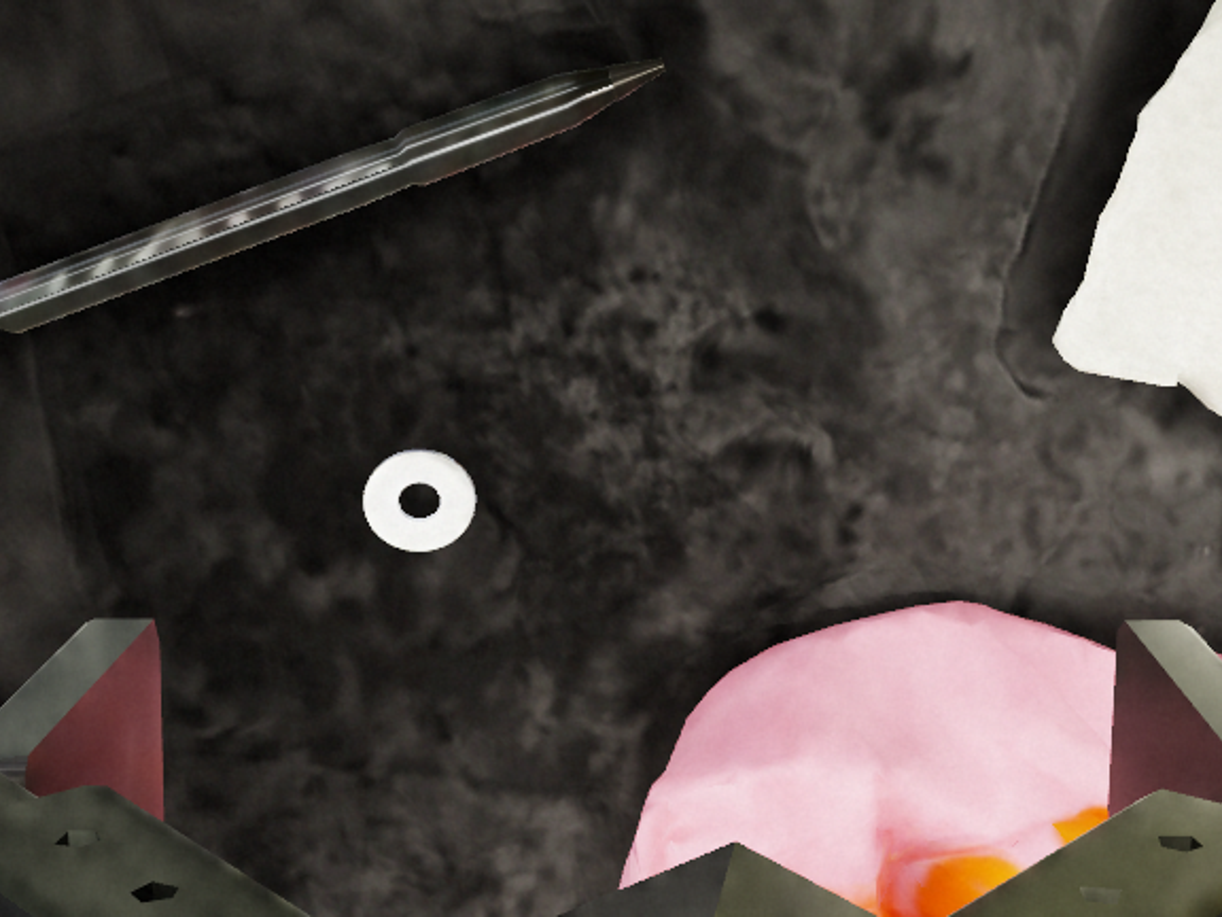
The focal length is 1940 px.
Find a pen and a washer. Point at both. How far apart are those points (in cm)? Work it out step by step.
Pen: at (145, 251), depth ≈ 35.7 cm
Washer: at (444, 474), depth ≈ 38.4 cm
Gap in the image plane ≈ 6.7 cm
Depth gap = 38.4 - 35.7 = 2.7 cm
Distance = √(gap in the image plane² + depth gap²) = √(6.7² + 2.7²) = 7.2 cm
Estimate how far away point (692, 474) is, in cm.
38.9
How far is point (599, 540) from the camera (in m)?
0.393
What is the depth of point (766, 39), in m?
0.359
